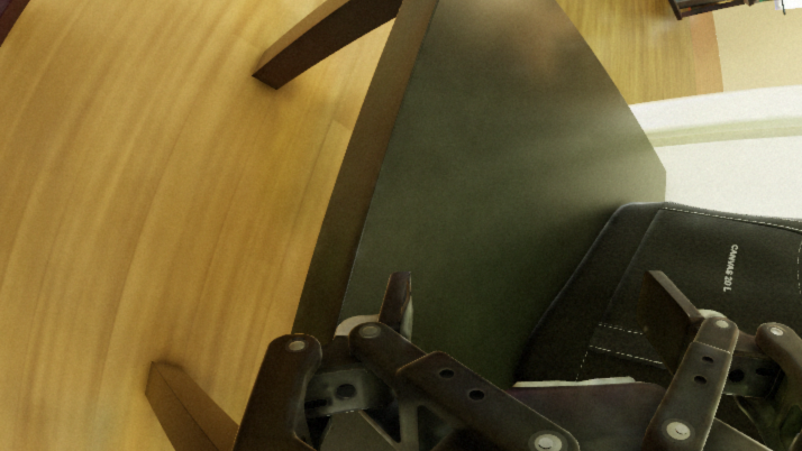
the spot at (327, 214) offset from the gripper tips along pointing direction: 11.5 cm.
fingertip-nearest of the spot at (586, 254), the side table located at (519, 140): The side table located at (519, 140).
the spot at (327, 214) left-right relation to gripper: Left.
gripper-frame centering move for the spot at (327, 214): Left: 10.7 cm, down: 1.0 cm.
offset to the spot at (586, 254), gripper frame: Right: 11.8 cm, down: 9.5 cm, forward: 26.0 cm.
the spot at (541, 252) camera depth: 38.0 cm.
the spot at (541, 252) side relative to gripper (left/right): Right.
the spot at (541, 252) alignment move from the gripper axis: Right: 5.5 cm, down: 7.1 cm.
